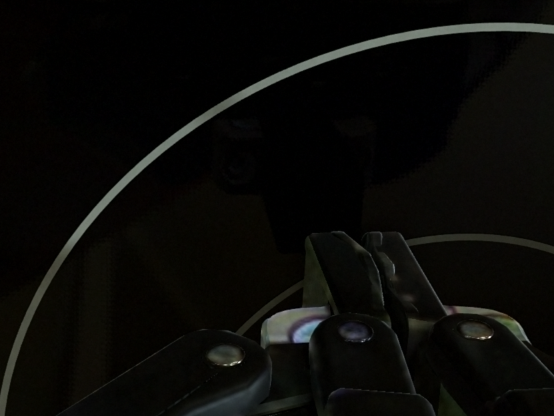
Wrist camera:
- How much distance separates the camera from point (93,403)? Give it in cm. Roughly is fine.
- Approximately 10 centimetres.
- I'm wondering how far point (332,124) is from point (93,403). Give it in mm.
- Approximately 86 millimetres.
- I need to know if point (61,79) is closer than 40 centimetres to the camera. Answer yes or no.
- Yes.
